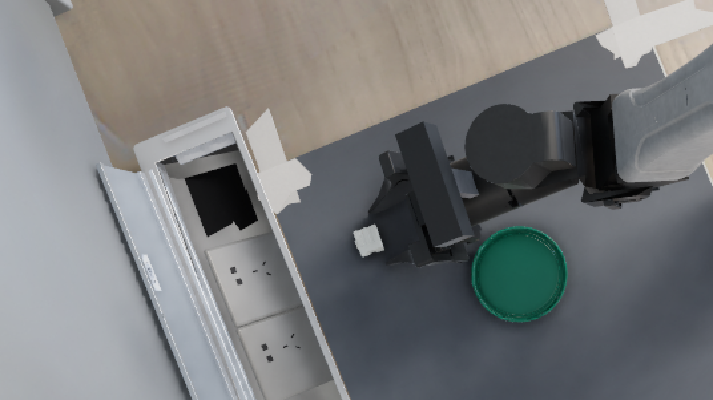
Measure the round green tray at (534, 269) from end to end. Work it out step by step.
Actual size ~ 9.3 cm
Endpoints: (470, 273), (568, 273)
Size in pixels = 568 - 470 = 98 px
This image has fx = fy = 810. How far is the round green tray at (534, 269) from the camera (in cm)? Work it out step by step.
Distance = focal length * actual size / size in pixels = 810 * 9.3 / 98 = 76.9 cm
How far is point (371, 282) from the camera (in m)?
0.788
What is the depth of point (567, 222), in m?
0.781
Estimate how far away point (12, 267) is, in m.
0.522
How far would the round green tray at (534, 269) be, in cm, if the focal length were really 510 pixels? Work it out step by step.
Distance = focal length * actual size / size in pixels = 510 * 9.3 / 98 = 48.4 cm
